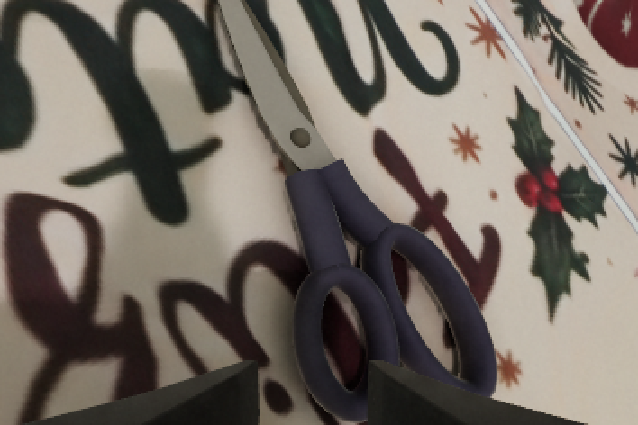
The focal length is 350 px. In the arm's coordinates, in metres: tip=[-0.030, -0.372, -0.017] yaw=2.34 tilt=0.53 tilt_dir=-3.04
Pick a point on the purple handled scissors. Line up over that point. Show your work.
Purple handled scissors: pixel (373, 294)
Spot straight below the gripper: (264, 366)
Error right in the picture: about 0.033 m
Error up in the picture: about 0.024 m
Picture right, in the arm's axes = (cos(yaw), sin(yaw)) = (cos(2.34), sin(2.34)) = (-0.696, 0.718)
Picture up, in the arm's axes = (-sin(yaw), cos(yaw)) = (-0.718, -0.696)
Move = error right * picture right + error up * picture up = 0.033 * (-0.696, 0.718) + 0.024 * (-0.718, -0.696) = (-0.040, 0.007) m
New position = tip + move = (-0.030, -0.372) + (-0.040, 0.007) = (-0.070, -0.365) m
Distance to move = sqrt((-0.040)^2 + 0.007^2) = 0.041 m
Lined up before the move (within 0.02 m)? 0.041 >= 0.02, so no
